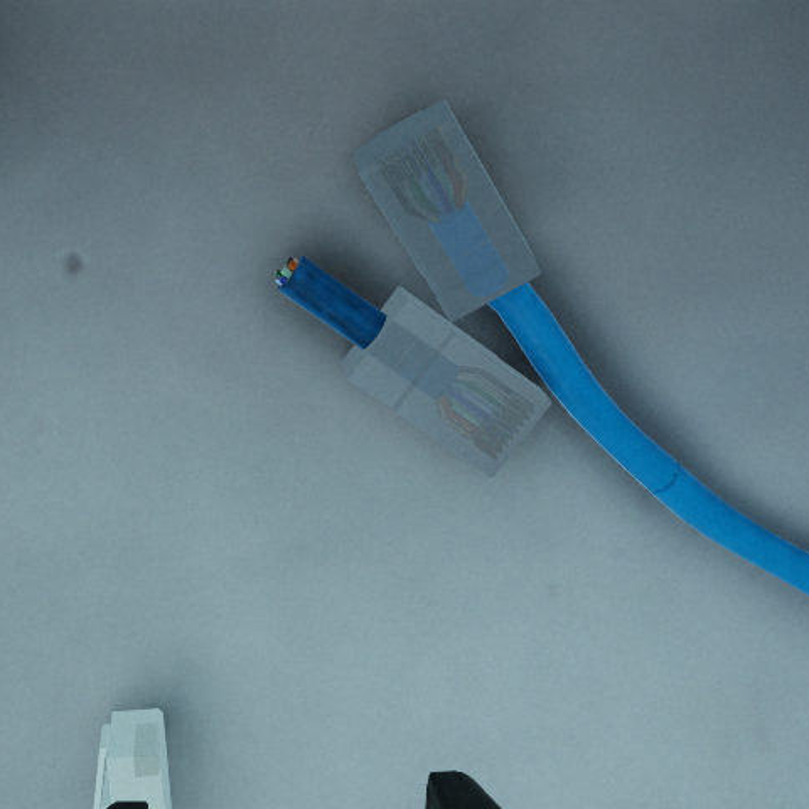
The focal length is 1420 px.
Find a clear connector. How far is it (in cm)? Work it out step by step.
Location: (450, 189)
Edge pixels: (395, 124), (495, 298)
Apparent size = sqrt((495 - 395)^2 + (298 - 124)^2) = 201 px
True size ≈ 2.3 cm
Depth = focal length * true size / apparent size = 1420 * 2.3 / 201 = 16.2 cm
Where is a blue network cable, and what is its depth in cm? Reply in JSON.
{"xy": [582, 393], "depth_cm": 16.9}
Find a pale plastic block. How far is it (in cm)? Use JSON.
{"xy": [125, 755], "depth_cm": 17.4}
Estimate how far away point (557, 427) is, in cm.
17.7
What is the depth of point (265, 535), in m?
0.179
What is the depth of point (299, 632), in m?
0.183
